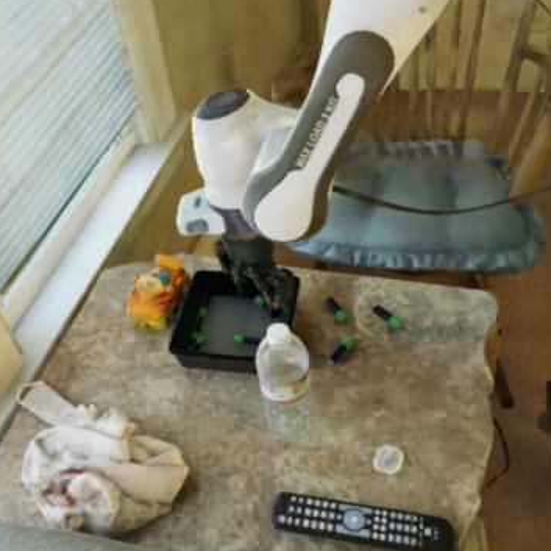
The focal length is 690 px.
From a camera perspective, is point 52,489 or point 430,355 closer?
point 52,489

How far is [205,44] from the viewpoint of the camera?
1.758 metres

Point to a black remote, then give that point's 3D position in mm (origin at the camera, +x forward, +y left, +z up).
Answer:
(356, 519), at (809, -95, -287)

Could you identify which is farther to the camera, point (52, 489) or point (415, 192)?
point (415, 192)

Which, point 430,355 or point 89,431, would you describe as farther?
point 430,355

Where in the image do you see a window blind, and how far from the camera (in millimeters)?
(49, 147), 1151 millimeters

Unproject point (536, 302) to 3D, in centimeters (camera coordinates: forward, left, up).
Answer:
(181.9, -66.5, -7.1)

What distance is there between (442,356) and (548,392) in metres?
0.585

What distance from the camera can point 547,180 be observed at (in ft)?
7.091

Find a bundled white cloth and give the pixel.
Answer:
(71, 478)

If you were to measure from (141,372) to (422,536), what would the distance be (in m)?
0.469

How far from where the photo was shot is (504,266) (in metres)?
1.294

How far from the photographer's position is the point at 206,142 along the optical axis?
2.713 feet

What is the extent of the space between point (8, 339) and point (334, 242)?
63.2cm

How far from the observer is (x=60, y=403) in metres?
0.993

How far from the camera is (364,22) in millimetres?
659

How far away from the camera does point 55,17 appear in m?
1.144

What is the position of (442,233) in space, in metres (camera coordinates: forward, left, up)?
(1.344, -0.315, 0.078)

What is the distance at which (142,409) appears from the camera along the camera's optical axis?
3.222 feet

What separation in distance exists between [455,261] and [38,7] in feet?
2.731
